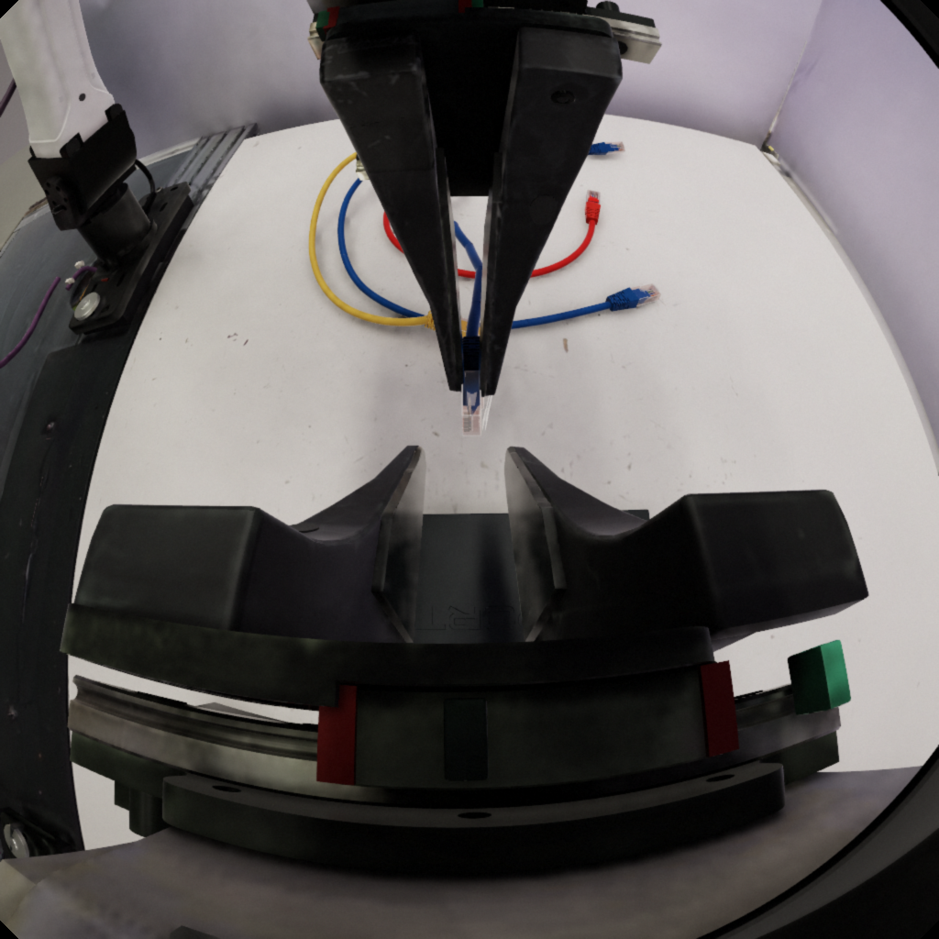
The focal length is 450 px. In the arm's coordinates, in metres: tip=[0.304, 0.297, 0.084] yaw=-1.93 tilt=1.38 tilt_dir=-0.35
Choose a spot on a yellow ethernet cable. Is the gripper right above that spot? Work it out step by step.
Yellow ethernet cable: pixel (377, 320)
Where the gripper would land: (468, 521)
Error right in the picture ≈ -0.058 m
Error up in the picture ≈ 0.134 m
Picture right, in the arm's axes = (cos(yaw), sin(yaw)) = (cos(-1.93), sin(-1.93)) = (-0.352, -0.936)
Picture up, in the arm's axes = (-sin(yaw), cos(yaw)) = (0.936, -0.352)
Move = error right × picture right + error up × picture up = -0.058 × (-0.352, -0.936) + 0.134 × (0.936, -0.352) = (0.146, 0.007) m
New position = tip + move = (0.304, 0.297) + (0.146, 0.007) = (0.450, 0.304) m
Length of the move = √(0.146² + 0.007²) = 0.146 m
Lined up (within 0.02 m)? 0.146 ≥ 0.02, so no
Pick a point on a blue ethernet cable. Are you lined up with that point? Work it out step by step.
Blue ethernet cable: pixel (342, 213)
Where the gripper would land: (468, 521)
Error right in the picture ≈ -0.097 m
Error up in the picture ≈ 0.246 m
Picture right, in the arm's axes = (cos(yaw), sin(yaw)) = (cos(-1.93), sin(-1.93)) = (-0.352, -0.936)
Picture up, in the arm's axes = (-sin(yaw), cos(yaw)) = (0.936, -0.352)
Move = error right × picture right + error up × picture up = -0.097 × (-0.352, -0.936) + 0.246 × (0.936, -0.352) = (0.264, 0.004) m
New position = tip + move = (0.304, 0.297) + (0.264, 0.004) = (0.568, 0.301) m
Length of the move = √(0.264² + 0.004²) = 0.264 m
Lined up (within 0.02 m)? 0.264 ≥ 0.02, so no
